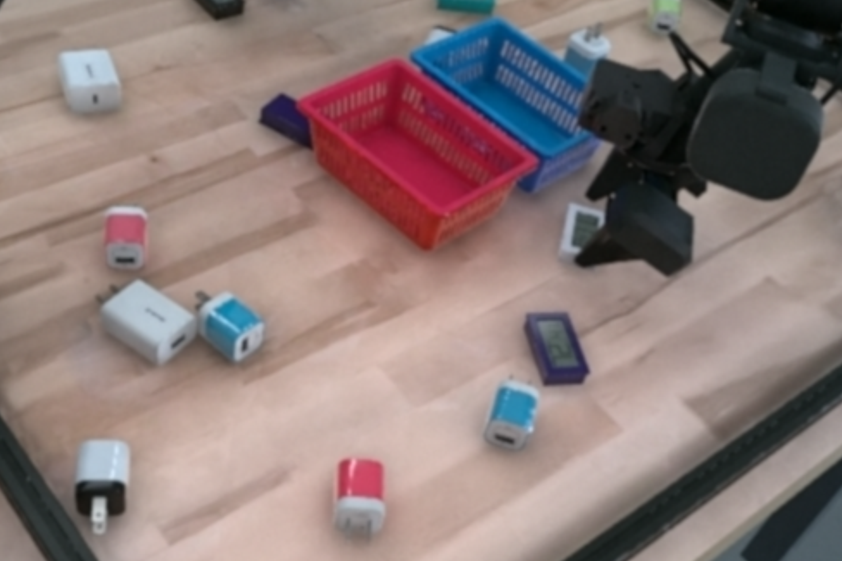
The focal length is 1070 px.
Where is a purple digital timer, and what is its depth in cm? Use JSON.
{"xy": [563, 356], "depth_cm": 74.7}
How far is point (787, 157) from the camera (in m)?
0.631
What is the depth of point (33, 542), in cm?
60.3
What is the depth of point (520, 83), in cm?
94.6
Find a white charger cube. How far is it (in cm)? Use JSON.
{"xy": [156, 325], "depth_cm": 69.4}
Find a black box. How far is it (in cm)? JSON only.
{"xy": [223, 7], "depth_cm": 95.9}
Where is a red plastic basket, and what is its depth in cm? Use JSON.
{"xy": [444, 194], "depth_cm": 85.9}
